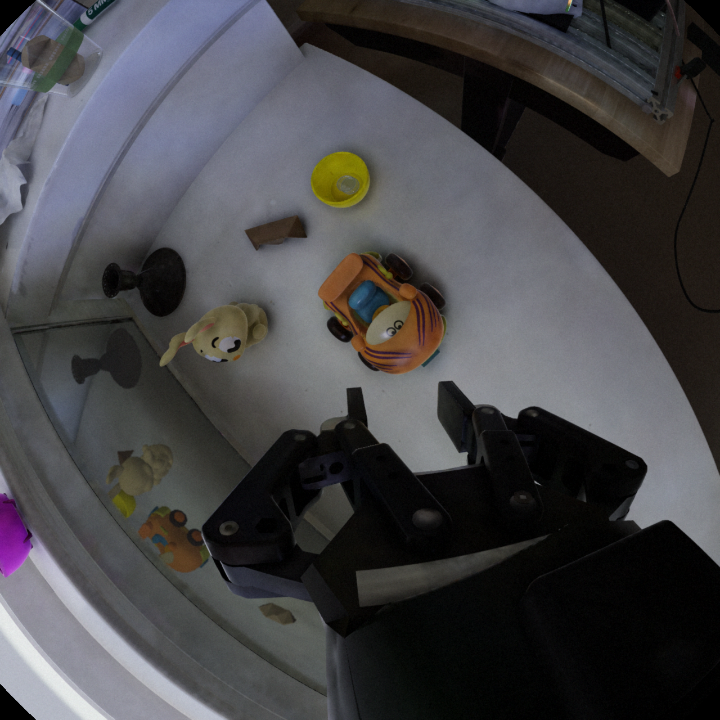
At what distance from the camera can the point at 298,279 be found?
35.1cm

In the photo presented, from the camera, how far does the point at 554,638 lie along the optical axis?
22 millimetres

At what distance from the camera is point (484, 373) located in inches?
12.74

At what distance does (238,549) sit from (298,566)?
15 mm

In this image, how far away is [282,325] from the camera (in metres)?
0.364

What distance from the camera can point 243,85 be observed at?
284 millimetres

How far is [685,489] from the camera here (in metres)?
0.277

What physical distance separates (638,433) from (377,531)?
390mm

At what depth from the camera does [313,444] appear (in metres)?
0.113

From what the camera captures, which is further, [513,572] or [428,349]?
[428,349]

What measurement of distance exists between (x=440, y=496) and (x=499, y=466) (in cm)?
1.9

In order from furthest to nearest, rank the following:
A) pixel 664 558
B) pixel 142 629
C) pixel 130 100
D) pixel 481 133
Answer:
1. pixel 481 133
2. pixel 130 100
3. pixel 142 629
4. pixel 664 558

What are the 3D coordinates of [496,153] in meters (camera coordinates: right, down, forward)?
(0.307, -0.464, 0.609)

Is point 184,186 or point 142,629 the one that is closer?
point 142,629

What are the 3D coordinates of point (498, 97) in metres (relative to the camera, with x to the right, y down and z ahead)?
(0.213, -0.406, 0.372)

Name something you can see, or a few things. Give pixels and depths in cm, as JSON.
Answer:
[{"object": "yellow cup", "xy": [324, 183], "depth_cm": 31.9}, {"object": "cream bunny toy", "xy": [229, 340], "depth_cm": 28.2}, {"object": "orange toy car", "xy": [370, 311], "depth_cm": 29.5}, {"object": "black candle holder", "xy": [155, 279], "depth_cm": 36.5}]

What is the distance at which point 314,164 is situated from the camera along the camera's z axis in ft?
1.071

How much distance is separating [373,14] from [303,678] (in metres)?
0.792
